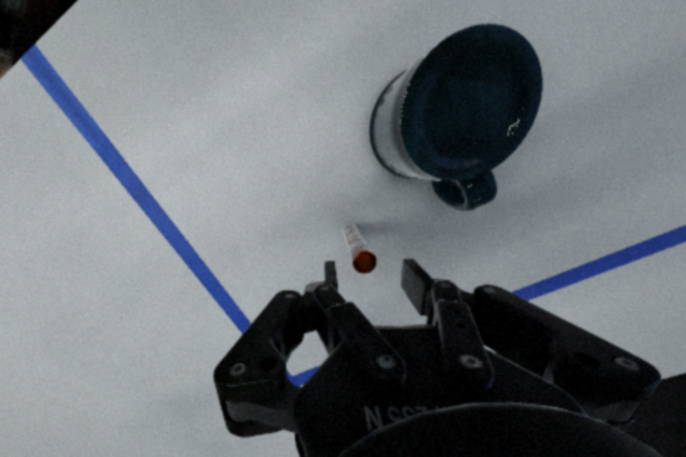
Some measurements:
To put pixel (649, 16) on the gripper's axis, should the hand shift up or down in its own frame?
up
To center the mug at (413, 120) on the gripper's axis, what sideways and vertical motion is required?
right: 3.0 centimetres, up: 10.1 centimetres
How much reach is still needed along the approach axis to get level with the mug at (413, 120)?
3.5 centimetres
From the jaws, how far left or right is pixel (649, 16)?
right: 25.4 centimetres
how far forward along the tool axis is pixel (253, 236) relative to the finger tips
12.9 centimetres
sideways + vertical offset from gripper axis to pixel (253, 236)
left: 11.9 centimetres, down: 1.6 centimetres
